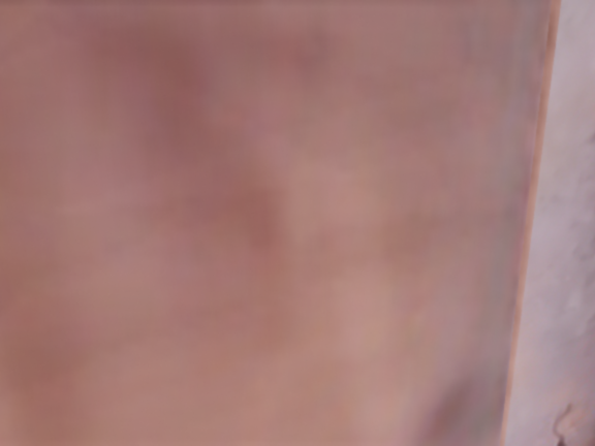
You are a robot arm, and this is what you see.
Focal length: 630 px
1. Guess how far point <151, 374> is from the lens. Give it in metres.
About 0.072 m.
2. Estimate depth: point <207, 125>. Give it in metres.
Point <207, 125> sits about 0.066 m away.
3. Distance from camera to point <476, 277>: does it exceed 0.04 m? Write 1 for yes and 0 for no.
1
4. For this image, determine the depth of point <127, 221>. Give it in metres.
Maybe 0.065 m.
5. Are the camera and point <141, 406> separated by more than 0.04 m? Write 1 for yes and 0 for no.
1
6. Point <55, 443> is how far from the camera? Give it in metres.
Point <55, 443> sits about 0.069 m away.
